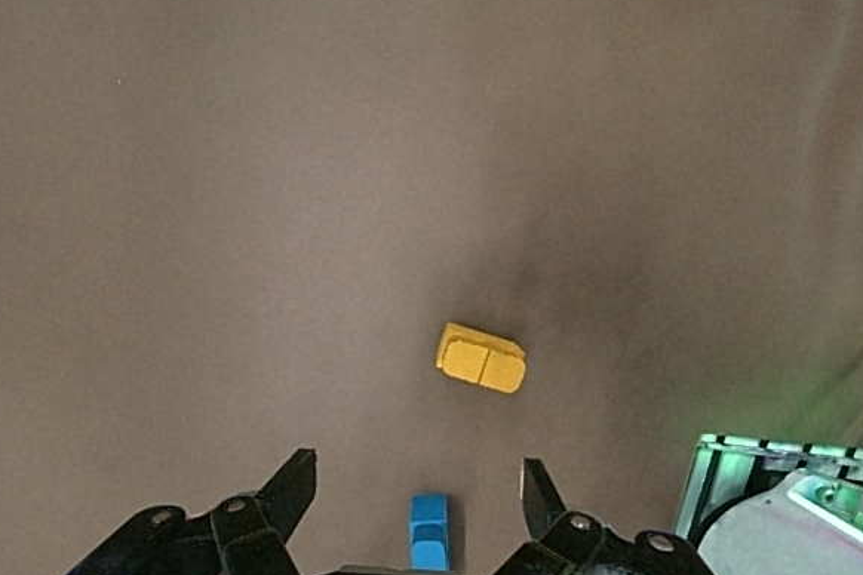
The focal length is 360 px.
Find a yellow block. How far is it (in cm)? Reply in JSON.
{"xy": [455, 343], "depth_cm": 25.5}
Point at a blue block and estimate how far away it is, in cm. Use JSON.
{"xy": [430, 514], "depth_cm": 31.3}
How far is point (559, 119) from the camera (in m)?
0.279
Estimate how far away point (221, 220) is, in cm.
29.9
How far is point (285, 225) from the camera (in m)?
0.299
